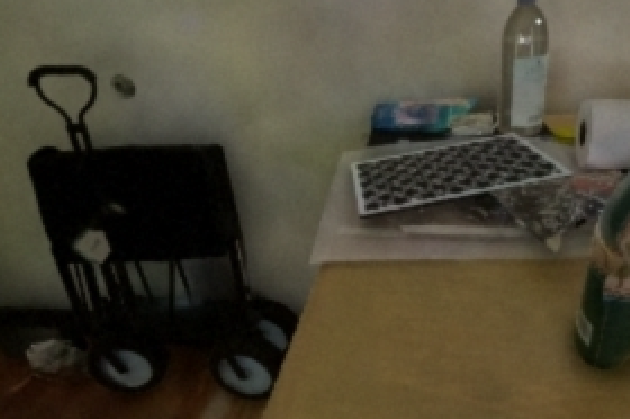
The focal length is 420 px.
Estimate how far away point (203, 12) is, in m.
0.960
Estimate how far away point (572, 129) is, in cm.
81.9
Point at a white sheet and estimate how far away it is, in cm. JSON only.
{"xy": [343, 221], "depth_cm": 60.4}
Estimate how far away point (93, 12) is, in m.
1.002
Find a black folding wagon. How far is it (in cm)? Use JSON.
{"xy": [93, 221], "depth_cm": 104.5}
